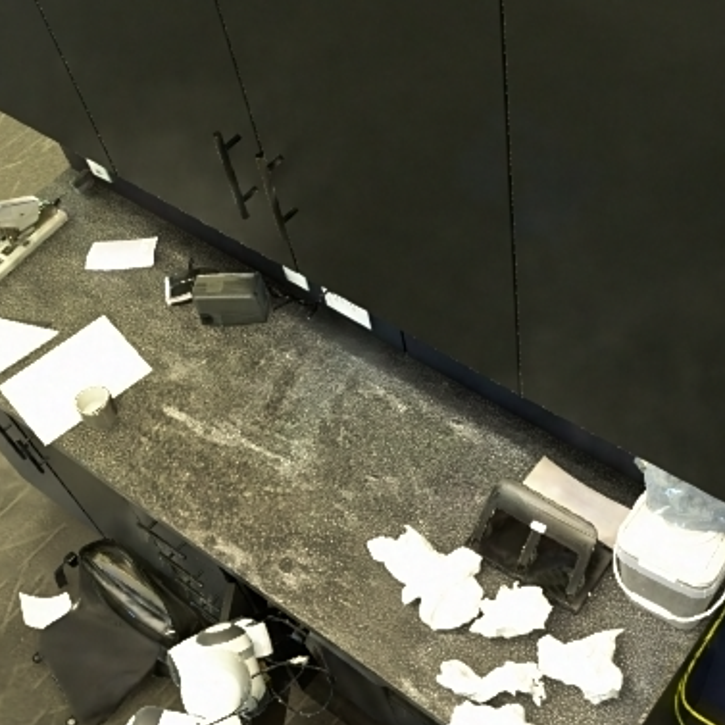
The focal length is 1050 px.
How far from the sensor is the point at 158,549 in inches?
103.68

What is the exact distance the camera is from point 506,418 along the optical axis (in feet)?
7.407

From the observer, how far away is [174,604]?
280.8 cm

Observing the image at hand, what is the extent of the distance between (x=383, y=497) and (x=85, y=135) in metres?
0.896

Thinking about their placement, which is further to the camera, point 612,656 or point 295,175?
point 612,656

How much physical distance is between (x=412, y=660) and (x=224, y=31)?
117.2 cm

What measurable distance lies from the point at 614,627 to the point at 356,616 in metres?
0.500

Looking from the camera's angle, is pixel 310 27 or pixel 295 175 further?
pixel 295 175

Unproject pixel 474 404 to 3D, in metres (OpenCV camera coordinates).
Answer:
(0.246, 0.094, 2.293)

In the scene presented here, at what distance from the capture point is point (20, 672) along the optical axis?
119.07 inches

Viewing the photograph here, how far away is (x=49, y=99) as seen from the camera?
187.1cm

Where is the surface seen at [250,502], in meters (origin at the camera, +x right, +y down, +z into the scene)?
(-0.235, 0.299, 2.228)

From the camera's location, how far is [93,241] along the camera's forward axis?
9.139 feet

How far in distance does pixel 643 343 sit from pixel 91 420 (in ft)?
4.946

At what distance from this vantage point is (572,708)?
6.060ft

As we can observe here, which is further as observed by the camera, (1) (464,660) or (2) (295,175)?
(1) (464,660)

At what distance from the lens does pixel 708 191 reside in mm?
983
